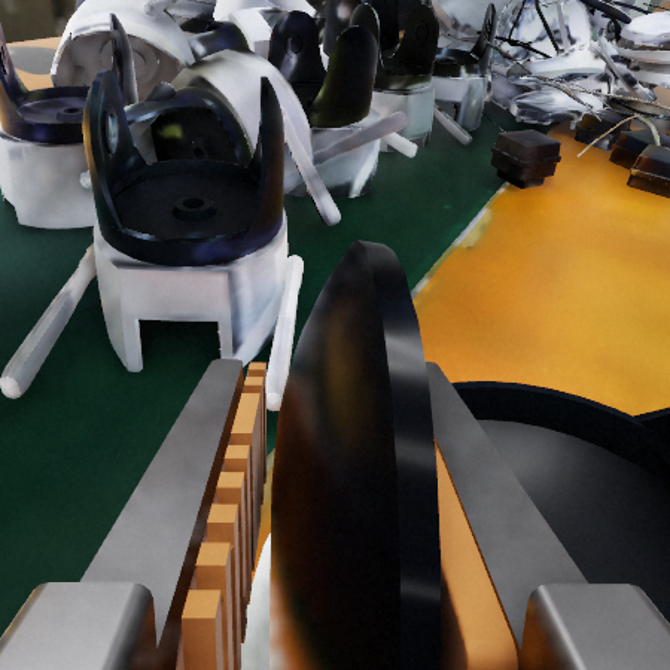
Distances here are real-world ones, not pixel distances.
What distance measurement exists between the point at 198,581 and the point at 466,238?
40.0cm

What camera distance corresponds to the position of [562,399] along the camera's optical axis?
0.127 meters

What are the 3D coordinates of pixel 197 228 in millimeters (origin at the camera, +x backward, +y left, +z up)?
(-276, 74, 59)

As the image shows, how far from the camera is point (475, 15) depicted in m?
0.651

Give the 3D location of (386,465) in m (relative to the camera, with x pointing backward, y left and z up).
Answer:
(-0.039, -0.003, -0.008)

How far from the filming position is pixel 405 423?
0.039 meters

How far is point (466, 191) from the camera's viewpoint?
510mm

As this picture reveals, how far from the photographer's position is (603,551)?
11.1cm

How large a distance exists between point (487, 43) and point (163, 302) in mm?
528

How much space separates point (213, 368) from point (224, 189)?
268 millimetres

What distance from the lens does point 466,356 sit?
30.5cm

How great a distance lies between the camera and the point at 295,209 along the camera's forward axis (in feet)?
1.481

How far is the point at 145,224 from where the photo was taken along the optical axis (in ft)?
0.895

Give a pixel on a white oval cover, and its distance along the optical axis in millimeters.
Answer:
(637, 32), 623 millimeters

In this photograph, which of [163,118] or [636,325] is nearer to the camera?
[636,325]

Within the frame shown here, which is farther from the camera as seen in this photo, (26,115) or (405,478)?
(26,115)

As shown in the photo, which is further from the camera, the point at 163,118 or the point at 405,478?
the point at 163,118

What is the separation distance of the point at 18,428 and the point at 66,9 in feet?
3.877
